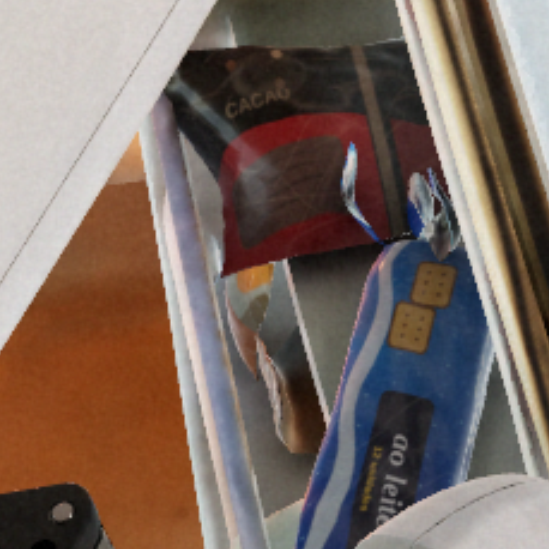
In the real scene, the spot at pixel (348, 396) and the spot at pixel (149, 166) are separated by 0.245 m, point to point.
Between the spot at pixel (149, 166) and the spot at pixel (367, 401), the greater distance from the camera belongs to the spot at pixel (149, 166).
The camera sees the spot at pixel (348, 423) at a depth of 1.080 m.
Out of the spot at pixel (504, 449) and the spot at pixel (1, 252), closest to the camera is the spot at pixel (1, 252).
